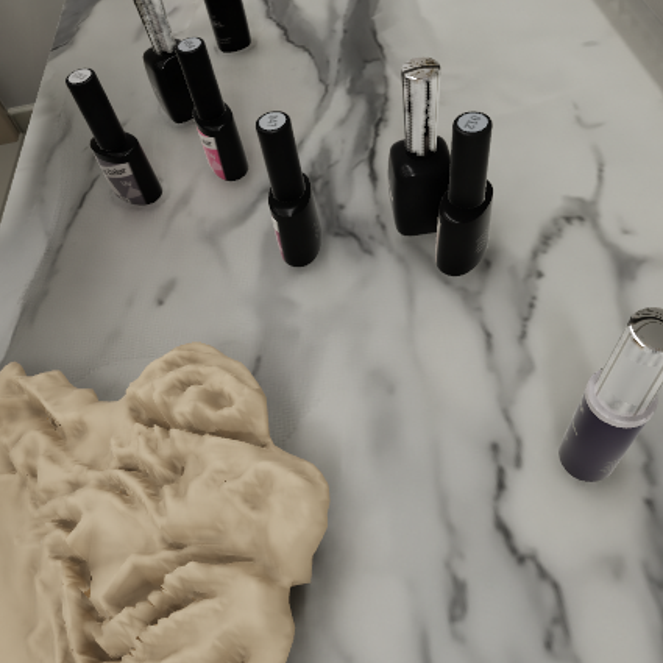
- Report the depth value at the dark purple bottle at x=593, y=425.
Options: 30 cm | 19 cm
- 19 cm
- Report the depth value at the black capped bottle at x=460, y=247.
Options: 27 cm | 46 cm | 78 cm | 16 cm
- 27 cm
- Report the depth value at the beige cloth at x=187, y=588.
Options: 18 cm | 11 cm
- 18 cm
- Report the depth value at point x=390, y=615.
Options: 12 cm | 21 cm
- 21 cm
